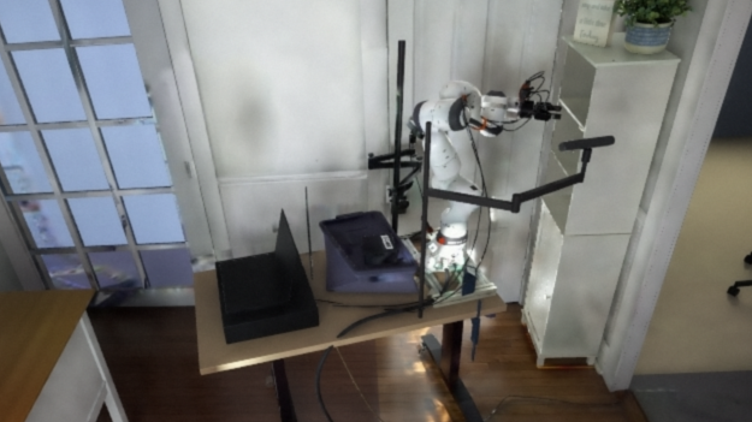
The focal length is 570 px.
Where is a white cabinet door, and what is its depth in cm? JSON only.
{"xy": [533, 315], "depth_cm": 308.6}
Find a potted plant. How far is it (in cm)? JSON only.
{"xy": [655, 37], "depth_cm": 208.6}
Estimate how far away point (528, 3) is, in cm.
249.4
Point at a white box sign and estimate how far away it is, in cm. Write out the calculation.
Position in the image: (591, 11)
Opposite edges: (576, 16), (614, 23)
Size in the image = √((614 - 576)² + (23 - 16)²) = 39 px
Actual size ≈ 15.3 cm
Depth = focal length × actual size / size in the image = 570 × 15.3 / 39 = 223.6 cm
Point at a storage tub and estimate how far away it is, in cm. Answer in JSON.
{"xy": [342, 277], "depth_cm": 232.9}
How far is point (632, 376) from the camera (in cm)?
281.1
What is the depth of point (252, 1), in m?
2.54
